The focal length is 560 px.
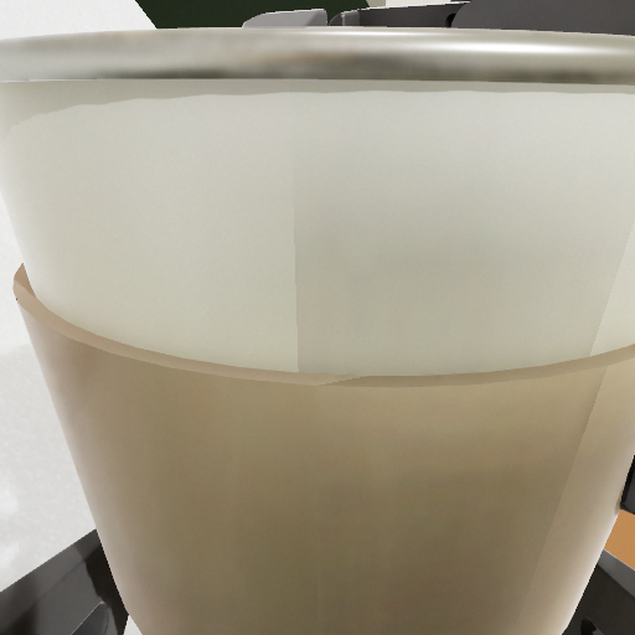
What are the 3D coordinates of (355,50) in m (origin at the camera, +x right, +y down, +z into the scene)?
(0.002, -0.013, 0.026)

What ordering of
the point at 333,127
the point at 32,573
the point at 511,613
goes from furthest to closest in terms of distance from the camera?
1. the point at 32,573
2. the point at 511,613
3. the point at 333,127

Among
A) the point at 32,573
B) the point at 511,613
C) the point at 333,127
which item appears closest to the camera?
the point at 333,127

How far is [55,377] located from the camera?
4.8 cm

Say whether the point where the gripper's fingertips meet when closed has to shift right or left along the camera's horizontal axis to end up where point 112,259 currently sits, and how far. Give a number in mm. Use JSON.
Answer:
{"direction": "left", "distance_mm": 18}

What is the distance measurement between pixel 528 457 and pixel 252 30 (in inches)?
1.29

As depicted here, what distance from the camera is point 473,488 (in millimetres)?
40

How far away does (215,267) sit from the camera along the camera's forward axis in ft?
0.114

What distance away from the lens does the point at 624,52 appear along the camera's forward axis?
0.028 m

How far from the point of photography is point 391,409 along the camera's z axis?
0.119 feet

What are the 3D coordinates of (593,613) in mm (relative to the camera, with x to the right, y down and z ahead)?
(43, 46, 87)

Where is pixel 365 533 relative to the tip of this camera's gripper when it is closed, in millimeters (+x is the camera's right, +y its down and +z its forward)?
(-1, -27, -64)

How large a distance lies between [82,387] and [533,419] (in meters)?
0.034

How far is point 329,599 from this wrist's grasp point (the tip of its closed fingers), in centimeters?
6.4

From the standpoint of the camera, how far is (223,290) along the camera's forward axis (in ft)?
0.116

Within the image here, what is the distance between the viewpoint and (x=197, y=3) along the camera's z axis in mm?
1387

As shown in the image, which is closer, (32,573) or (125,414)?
(125,414)

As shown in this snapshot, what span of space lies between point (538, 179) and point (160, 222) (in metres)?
0.022

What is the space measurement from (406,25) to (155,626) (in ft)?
0.444

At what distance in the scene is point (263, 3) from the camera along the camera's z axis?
1367mm

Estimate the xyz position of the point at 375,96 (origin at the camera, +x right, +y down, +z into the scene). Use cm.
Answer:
(0.3, -1.1, 2.9)

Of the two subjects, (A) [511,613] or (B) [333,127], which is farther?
(A) [511,613]

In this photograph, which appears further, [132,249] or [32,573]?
[32,573]

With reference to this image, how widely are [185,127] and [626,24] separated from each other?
9.6 centimetres

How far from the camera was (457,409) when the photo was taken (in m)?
0.037
